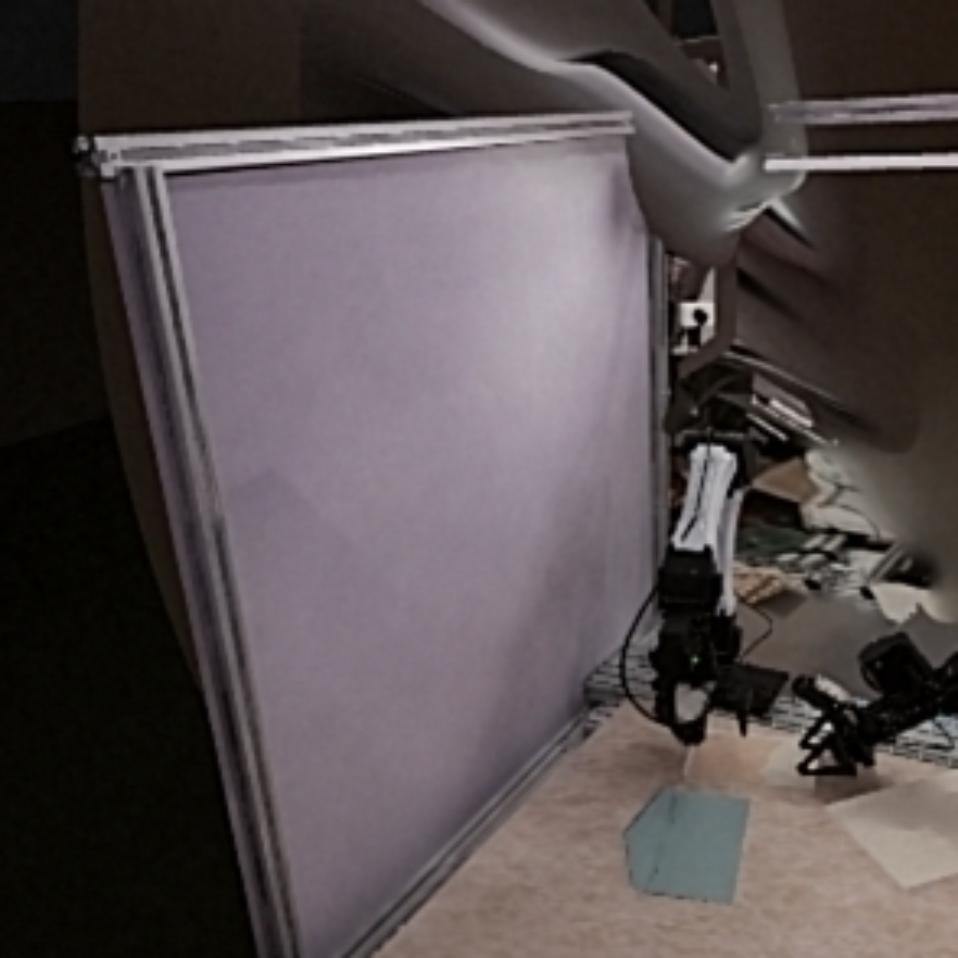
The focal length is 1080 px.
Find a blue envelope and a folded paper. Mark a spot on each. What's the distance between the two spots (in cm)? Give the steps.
Blue envelope: pixel (676, 835), depth ~ 141.4 cm
Folded paper: pixel (946, 839), depth ~ 138.6 cm
Offset in the image plane ~ 34.6 cm
Depth offset = 141.4 - 138.6 = 2.8 cm
Total distance = sqrt(offset in the image plane**2 + depth offset**2) = sqrt(34.6**2 + 2.8**2) = 34.7 cm
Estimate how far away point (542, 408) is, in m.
1.559
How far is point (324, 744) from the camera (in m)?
1.240
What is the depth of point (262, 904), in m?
1.165
